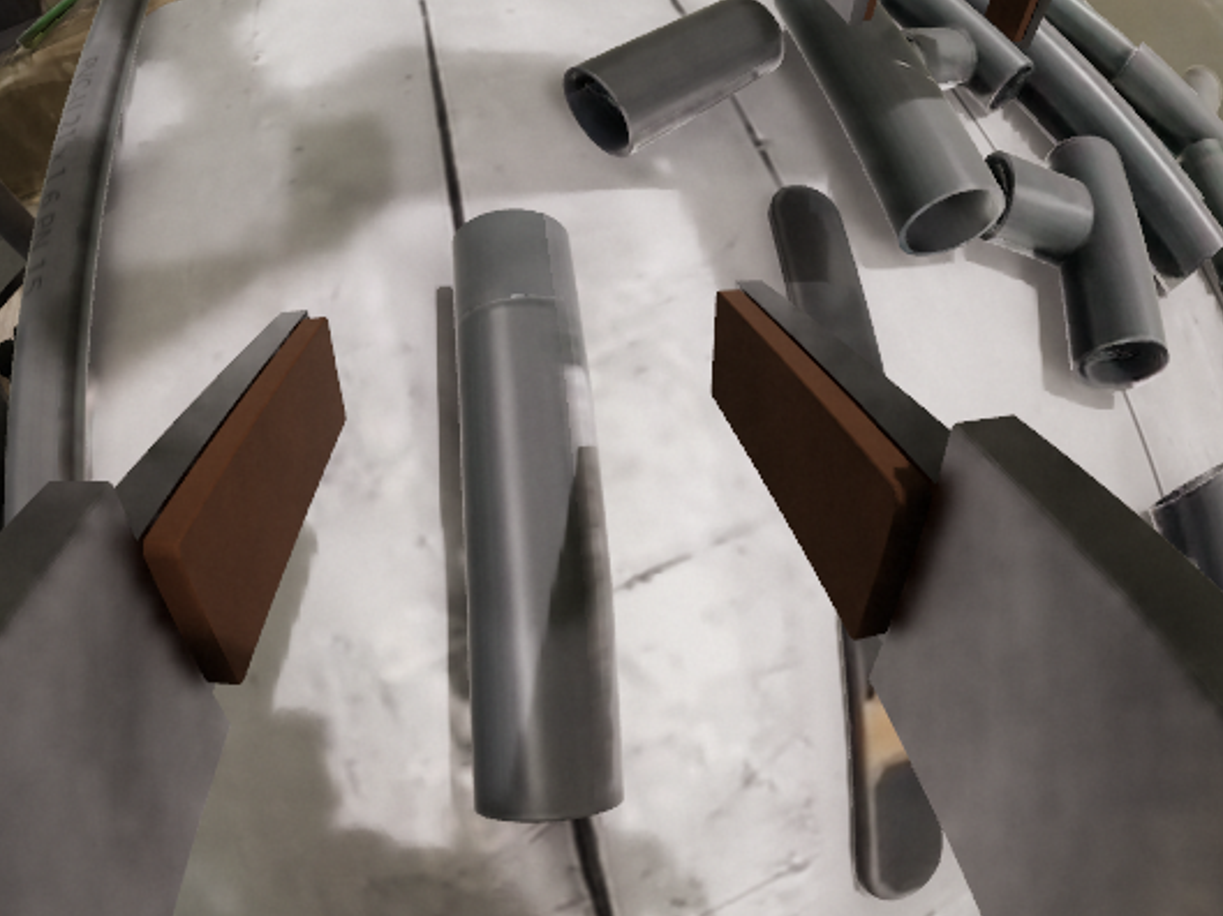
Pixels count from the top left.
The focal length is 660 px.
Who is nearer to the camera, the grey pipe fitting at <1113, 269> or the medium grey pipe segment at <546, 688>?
The medium grey pipe segment, it seems.
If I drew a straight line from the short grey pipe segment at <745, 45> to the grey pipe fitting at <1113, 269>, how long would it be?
It comes to 12.3 centimeters.
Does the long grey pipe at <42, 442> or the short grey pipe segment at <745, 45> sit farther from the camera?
The short grey pipe segment is the farther one.
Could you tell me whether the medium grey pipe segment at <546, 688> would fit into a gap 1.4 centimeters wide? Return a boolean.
False
